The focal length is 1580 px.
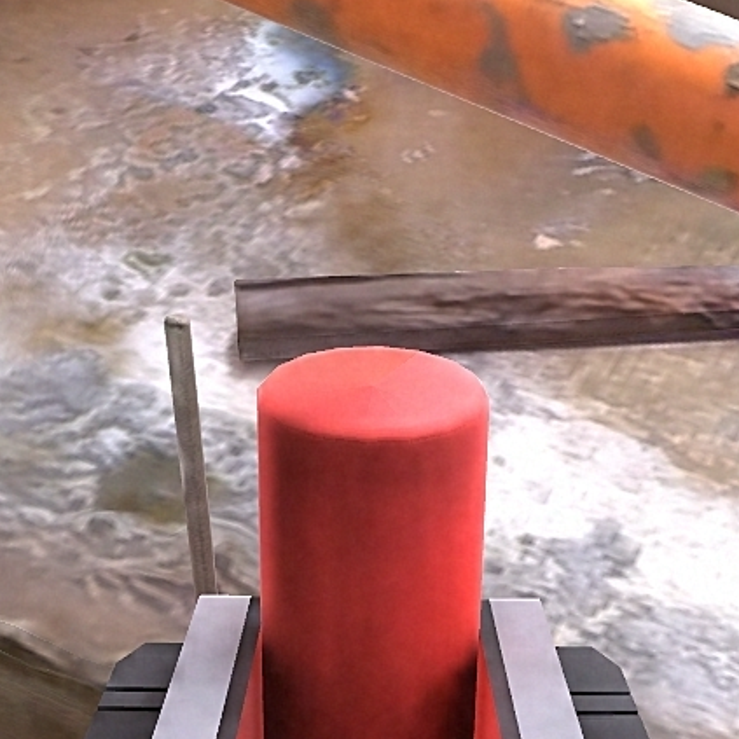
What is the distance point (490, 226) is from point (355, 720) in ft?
3.524

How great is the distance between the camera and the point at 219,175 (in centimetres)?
124.8

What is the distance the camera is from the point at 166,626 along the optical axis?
91.7cm

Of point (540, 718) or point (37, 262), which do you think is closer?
point (540, 718)

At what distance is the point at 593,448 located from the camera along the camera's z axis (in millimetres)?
1011

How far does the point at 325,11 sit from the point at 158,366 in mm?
358

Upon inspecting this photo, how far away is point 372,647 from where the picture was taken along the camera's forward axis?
138mm

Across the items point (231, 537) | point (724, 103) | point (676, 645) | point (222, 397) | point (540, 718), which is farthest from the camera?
point (222, 397)

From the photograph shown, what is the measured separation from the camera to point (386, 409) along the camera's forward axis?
13.5 centimetres

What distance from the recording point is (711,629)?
902mm

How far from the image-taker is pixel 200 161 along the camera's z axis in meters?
1.263

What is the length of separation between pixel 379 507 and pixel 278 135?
118.3cm

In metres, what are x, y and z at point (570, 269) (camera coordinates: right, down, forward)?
(0.139, -0.069, 1.095)

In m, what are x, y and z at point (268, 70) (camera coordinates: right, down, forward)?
(-0.087, -0.258, 1.378)

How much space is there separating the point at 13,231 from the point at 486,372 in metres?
0.377

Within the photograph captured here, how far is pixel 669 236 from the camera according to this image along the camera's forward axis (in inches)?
47.03

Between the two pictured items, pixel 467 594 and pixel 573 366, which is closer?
pixel 467 594
